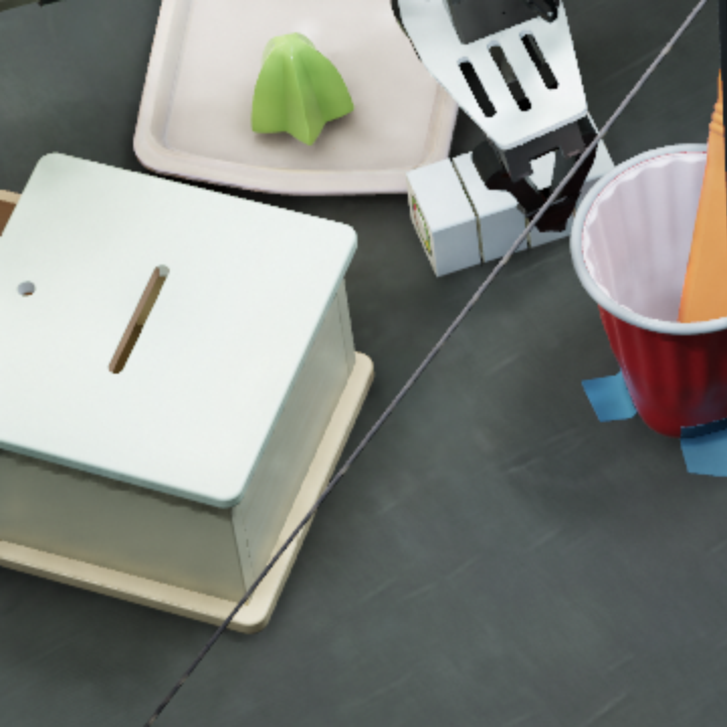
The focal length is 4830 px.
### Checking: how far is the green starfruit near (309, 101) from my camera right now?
Roughly 2.25 m

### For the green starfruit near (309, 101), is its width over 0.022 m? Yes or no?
Yes

